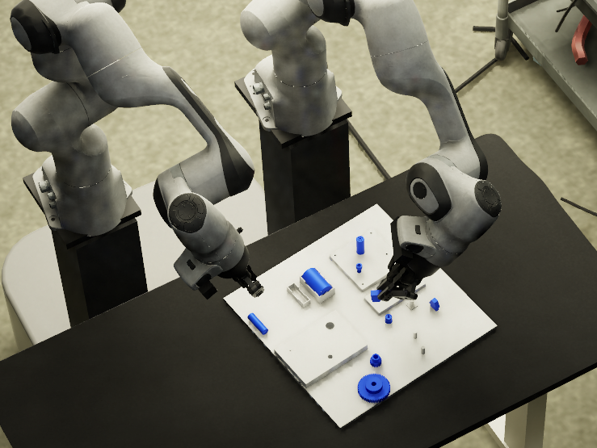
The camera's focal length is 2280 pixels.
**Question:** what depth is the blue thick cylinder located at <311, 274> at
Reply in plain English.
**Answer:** The blue thick cylinder located at <311, 274> sits 4.50 meters from the camera.

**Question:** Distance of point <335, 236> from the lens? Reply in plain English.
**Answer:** In camera coordinates, point <335, 236> has a depth of 4.60 meters.

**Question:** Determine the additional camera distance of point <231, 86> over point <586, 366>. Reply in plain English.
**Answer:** The distance from the camera to point <231, 86> minus the distance to point <586, 366> comes out to 1.54 meters.

